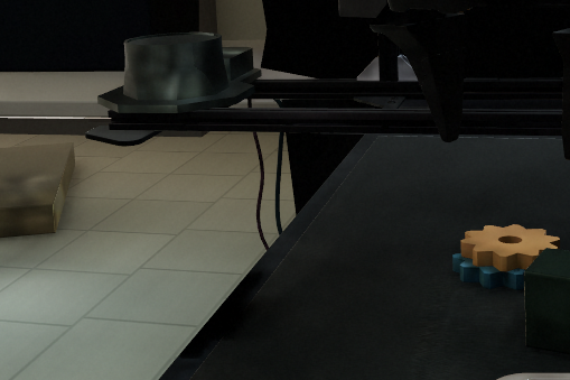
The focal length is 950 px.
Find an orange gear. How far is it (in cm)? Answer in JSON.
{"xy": [486, 252], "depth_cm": 51.0}
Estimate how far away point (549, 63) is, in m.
1.027
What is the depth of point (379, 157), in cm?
79.1
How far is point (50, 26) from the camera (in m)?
1.607
